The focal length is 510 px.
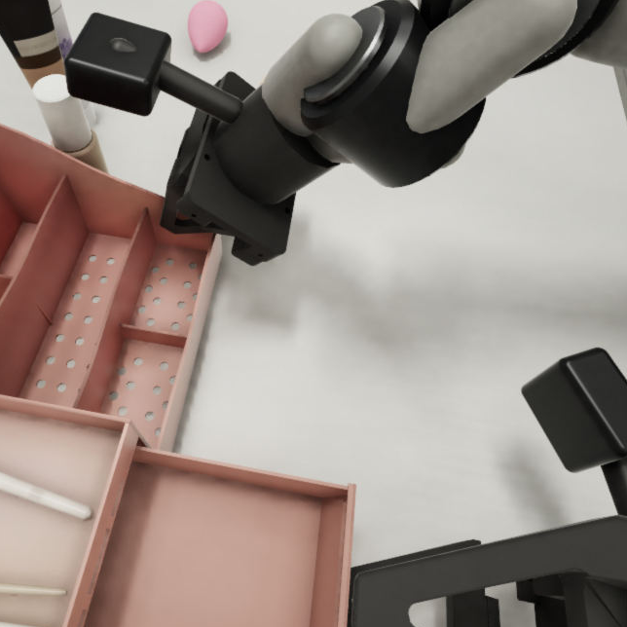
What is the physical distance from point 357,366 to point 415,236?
12.1 cm

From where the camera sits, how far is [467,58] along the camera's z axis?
0.166 m

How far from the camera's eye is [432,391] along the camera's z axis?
0.352m

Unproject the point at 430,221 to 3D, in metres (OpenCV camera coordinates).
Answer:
(0.091, -0.075, 0.416)

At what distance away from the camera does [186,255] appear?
0.371 m

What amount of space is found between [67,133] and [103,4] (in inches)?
12.25

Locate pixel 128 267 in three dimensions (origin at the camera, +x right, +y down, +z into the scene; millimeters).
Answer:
(-121, -30, 320)

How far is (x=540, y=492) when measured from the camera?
333mm

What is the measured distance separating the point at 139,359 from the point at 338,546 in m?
0.175

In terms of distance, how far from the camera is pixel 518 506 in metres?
0.327

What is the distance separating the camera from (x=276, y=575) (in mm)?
242

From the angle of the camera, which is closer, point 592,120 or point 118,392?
point 118,392

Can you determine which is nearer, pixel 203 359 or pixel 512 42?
pixel 512 42

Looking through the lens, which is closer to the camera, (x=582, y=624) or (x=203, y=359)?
(x=582, y=624)

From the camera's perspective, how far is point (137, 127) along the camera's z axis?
42.7 cm

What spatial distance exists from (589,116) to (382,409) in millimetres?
356

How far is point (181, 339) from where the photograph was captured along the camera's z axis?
326 mm
